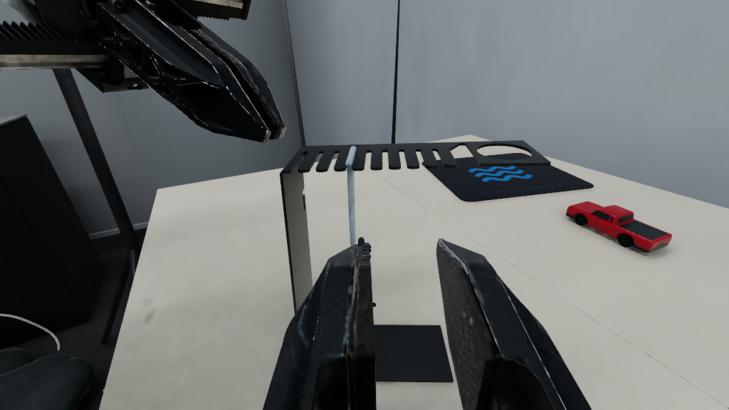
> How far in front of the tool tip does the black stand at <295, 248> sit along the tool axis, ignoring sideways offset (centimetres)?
That'd be 7.4 centimetres.
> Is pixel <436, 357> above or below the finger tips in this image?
Pixel <436, 357> appears below the finger tips in the image.
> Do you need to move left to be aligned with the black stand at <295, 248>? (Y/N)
Y
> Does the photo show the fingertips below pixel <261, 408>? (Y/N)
N.
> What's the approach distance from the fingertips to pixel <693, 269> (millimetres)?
About 196 millimetres, forward only.
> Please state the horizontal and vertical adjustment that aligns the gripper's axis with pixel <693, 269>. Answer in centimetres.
Aligning the claw with pixel <693, 269> in the gripper's frame takes 35.3 centimetres right and 16.2 centimetres down.
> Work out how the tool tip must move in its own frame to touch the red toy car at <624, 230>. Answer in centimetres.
Move the gripper 30.5 centimetres right, 14.3 centimetres down and 24.6 centimetres forward.
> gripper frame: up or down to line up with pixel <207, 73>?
For pointing at pixel <207, 73>, the required vertical shift in the gripper's frame is up.
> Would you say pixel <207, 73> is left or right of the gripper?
I'd say left.
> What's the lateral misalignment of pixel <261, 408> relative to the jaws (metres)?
Close to 0.088 metres left.
